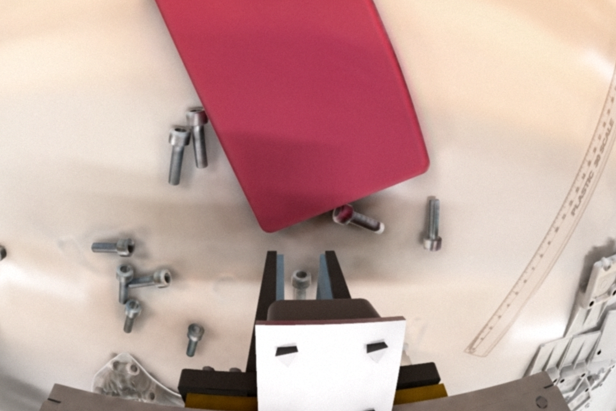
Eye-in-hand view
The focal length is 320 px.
> Based on the wrist camera, what up or down move of the end effector aligns it with the silver screw near column 158, row 278?
Down by 0.007 m.
> Along the approach direction, how far is the silver screw near column 158, row 278 past the fingertips?
0.006 m.
> The pink box near column 345, row 106: still ahead of the fingertips after they advance 0.027 m in the direction they face? (yes/no)
No.
> What distance is the clear ruler near column 517, row 305 from the robot's fingertips?
0.160 m.
